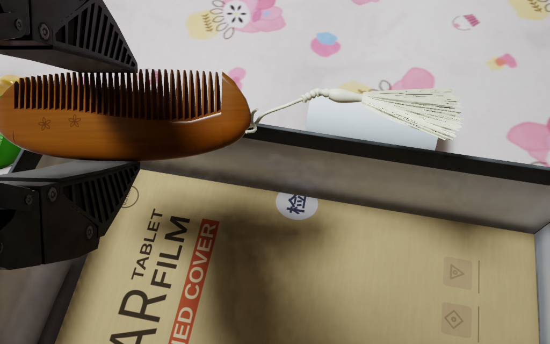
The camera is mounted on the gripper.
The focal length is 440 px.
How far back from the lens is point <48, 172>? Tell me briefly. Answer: Looking through the camera, point <48, 172> is about 157 millimeters away.
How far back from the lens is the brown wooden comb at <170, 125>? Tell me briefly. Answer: Looking through the camera, the brown wooden comb at <170, 125> is about 192 millimeters away.
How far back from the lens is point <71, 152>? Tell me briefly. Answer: Looking through the camera, point <71, 152> is about 199 millimeters away.
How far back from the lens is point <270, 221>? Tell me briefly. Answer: Looking through the camera, point <270, 221> is about 290 millimeters away.
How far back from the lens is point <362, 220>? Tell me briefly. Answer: Looking through the camera, point <362, 220> is about 288 millimeters away.
